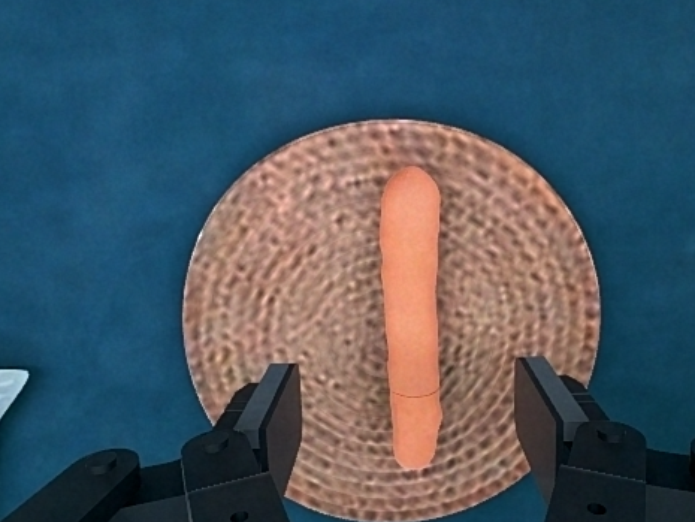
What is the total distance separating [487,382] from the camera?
0.225 m

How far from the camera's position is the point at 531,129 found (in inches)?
8.23

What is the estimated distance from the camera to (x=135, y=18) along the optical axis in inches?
8.39

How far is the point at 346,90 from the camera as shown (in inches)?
8.35

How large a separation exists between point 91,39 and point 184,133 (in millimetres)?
47

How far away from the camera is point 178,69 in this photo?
0.708 feet

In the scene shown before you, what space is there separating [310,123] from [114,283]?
0.099m

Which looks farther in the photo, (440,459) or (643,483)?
(440,459)

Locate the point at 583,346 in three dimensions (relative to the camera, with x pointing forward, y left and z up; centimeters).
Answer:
(22.0, -9.0, -3.2)

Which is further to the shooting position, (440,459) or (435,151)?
(440,459)

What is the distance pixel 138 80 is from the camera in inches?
8.58

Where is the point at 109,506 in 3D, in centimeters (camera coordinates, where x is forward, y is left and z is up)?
(10.0, 3.8, -3.9)

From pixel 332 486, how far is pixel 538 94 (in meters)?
0.172

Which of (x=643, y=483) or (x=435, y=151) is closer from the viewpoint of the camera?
(x=643, y=483)

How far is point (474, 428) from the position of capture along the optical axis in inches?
9.09

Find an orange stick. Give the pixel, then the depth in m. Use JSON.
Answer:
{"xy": [416, 283], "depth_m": 0.202}

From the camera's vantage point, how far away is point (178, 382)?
243 mm

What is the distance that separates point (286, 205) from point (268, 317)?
0.145ft
